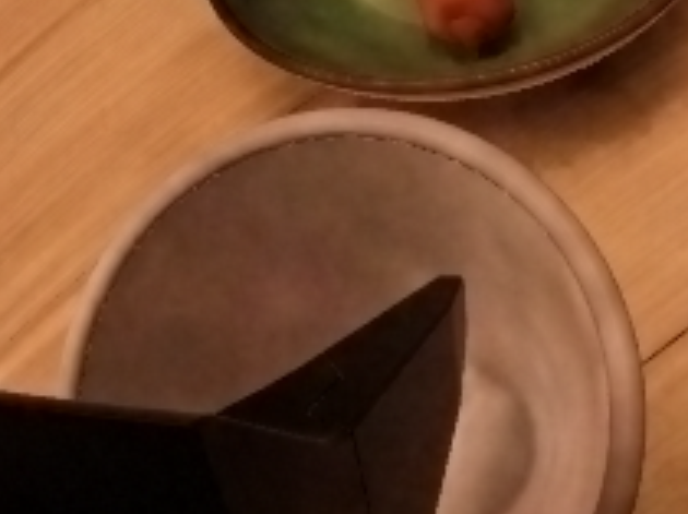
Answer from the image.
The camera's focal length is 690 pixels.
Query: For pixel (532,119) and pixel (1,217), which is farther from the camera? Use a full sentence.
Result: For pixel (532,119) versus pixel (1,217), the deeper object is pixel (1,217).
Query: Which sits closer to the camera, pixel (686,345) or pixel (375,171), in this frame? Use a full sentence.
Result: Checking pixel (686,345) against pixel (375,171), the one with less depth is pixel (375,171).
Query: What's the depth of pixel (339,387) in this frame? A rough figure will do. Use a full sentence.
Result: The distance between the lens and pixel (339,387) is 0.07 m.
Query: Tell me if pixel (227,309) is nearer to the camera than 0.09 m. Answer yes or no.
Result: No
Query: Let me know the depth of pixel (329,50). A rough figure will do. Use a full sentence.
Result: In this image, the depth of pixel (329,50) is roughly 0.25 m.
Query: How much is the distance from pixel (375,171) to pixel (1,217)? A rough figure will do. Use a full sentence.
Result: distance from pixel (375,171) to pixel (1,217) is roughly 0.26 m
